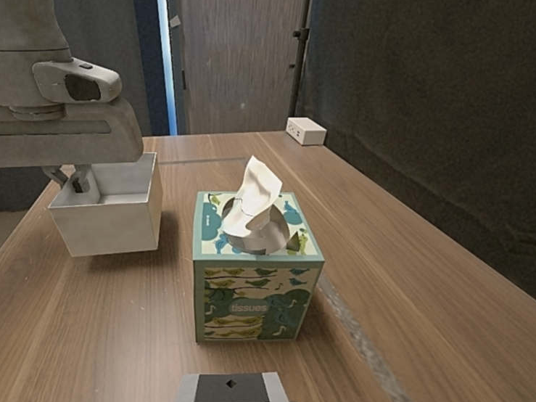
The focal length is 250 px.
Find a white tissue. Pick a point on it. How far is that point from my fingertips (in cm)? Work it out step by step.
Where the fingertips would meet: at (230, 393), depth ≈ 8.1 cm
White tissue: at (236, 218), depth ≈ 22.9 cm
Forward = object depth − fingertip depth = 22.9 − 8.1 = 14.8 cm
Right of the fingertips ≈ 0.5 cm
Down from the fingertips ≈ -6.3 cm
Distance = √(forward² + right² + down²) = √(14.8² + 0.5² + (-6.3)²) = 16.1 cm
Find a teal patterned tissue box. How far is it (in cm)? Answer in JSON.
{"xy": [238, 308], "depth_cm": 24.4}
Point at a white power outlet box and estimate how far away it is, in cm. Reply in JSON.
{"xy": [306, 130], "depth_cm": 74.7}
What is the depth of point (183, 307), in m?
0.32
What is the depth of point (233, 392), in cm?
6.7
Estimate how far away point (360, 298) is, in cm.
33.4
